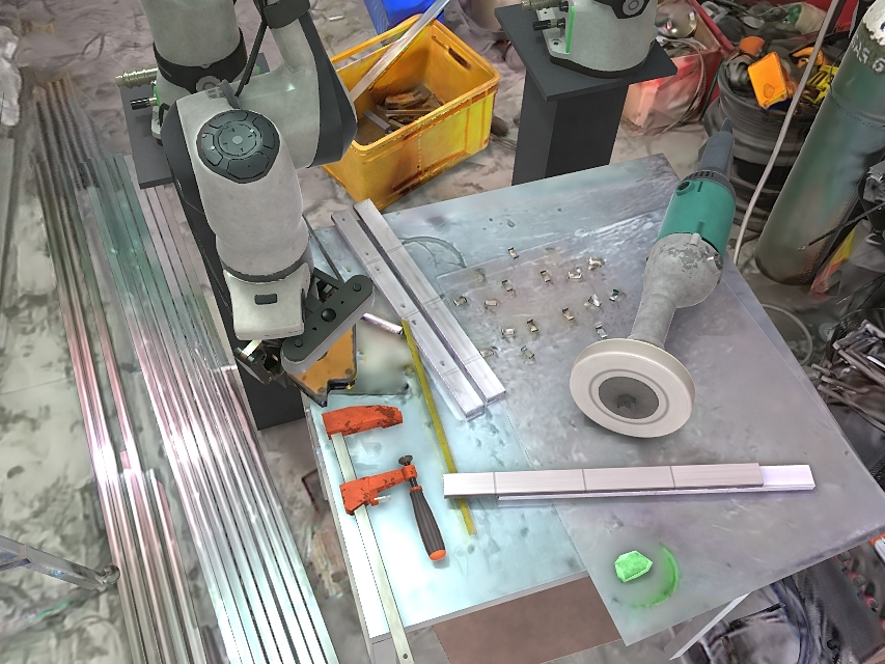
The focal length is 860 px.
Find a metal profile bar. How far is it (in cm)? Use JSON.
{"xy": [726, 477], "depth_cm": 95.2}
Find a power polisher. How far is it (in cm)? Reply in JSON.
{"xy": [623, 389], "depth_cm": 93.7}
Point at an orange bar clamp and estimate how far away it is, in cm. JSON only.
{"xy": [343, 420], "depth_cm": 98.1}
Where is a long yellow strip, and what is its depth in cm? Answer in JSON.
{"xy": [451, 466], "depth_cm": 96.8}
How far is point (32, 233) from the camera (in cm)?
225.9
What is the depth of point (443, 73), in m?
2.476
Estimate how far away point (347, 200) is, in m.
2.352
